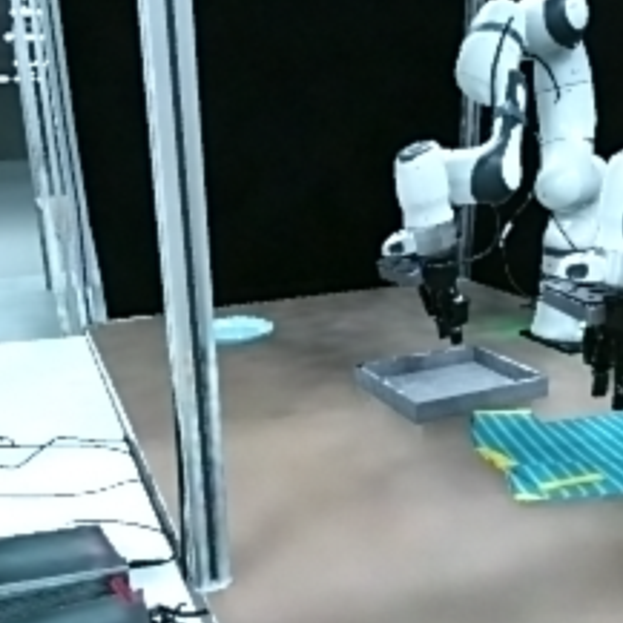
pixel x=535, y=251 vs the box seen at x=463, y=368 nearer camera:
box seen at x=463, y=368
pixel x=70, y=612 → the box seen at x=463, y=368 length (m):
0.98
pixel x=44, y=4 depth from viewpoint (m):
1.67
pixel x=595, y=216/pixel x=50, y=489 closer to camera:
pixel x=50, y=489
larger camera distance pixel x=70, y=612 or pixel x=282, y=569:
pixel x=282, y=569
